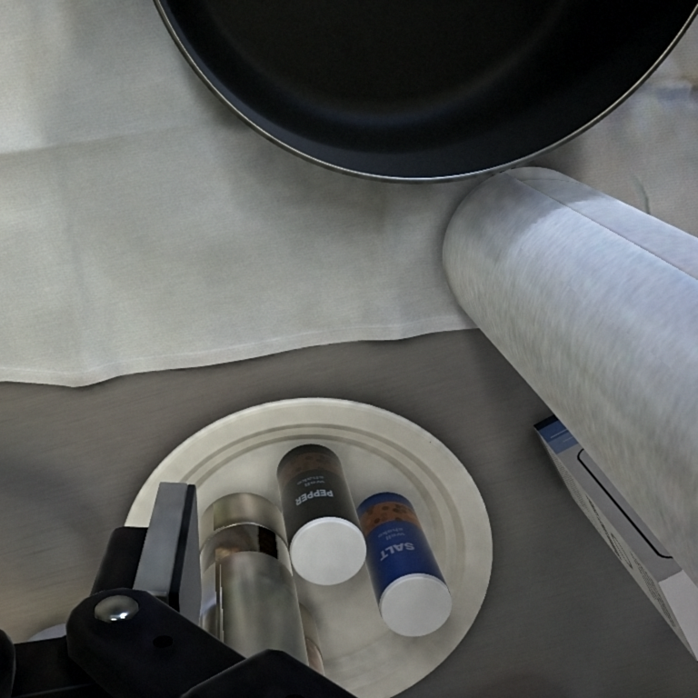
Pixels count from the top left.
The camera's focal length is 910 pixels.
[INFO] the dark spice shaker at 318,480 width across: 3.9 centimetres
